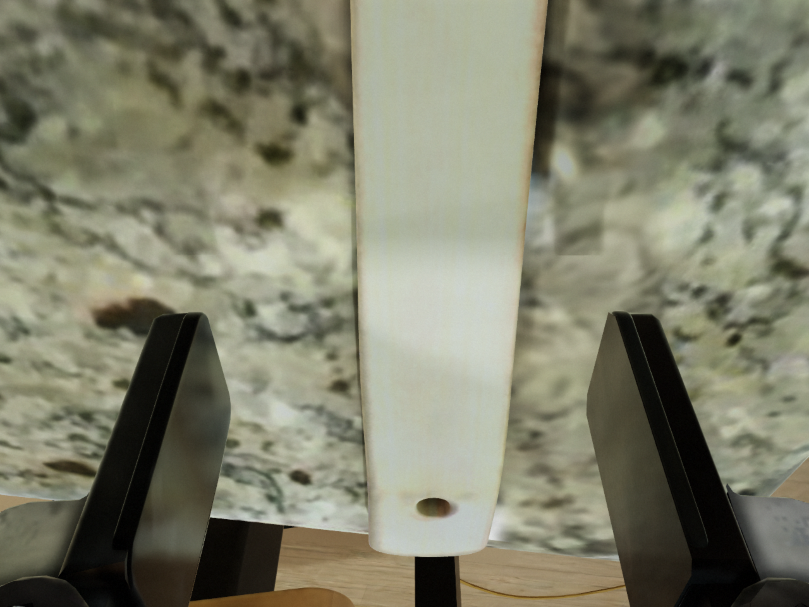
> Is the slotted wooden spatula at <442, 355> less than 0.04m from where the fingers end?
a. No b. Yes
b. Yes
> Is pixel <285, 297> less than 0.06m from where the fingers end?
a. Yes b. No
a. Yes
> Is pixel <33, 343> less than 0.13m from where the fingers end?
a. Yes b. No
a. Yes
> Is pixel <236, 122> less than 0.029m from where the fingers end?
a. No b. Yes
a. No
